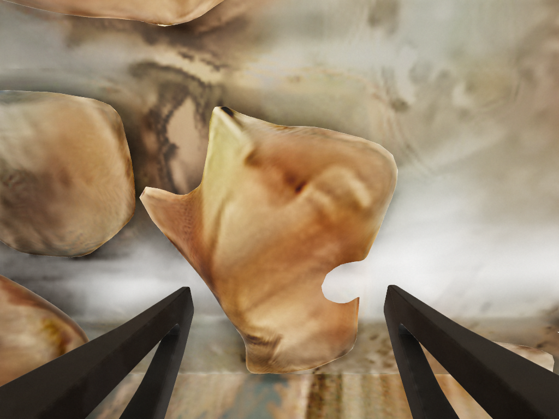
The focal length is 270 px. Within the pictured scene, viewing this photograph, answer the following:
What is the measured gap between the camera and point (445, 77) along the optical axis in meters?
0.094

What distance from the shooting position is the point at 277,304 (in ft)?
0.373

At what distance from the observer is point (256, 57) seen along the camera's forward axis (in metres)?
0.094

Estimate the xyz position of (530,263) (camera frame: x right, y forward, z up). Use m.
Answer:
(0.109, 0.117, -0.023)

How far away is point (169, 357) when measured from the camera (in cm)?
9.6

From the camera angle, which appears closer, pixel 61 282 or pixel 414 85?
pixel 414 85

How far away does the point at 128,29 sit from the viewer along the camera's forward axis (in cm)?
9.2

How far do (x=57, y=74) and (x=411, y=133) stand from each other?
132 mm

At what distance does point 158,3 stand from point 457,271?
0.504 ft

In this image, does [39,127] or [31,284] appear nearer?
[39,127]

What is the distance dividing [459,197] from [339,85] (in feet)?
0.216

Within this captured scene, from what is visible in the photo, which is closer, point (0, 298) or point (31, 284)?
point (0, 298)

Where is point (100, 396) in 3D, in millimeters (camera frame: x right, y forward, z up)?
(-41, 62, -43)

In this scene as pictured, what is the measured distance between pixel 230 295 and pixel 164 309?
2.2 cm

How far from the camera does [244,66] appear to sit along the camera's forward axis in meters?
0.095

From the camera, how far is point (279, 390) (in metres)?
0.136

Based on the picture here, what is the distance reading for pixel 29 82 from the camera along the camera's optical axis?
3.90 inches
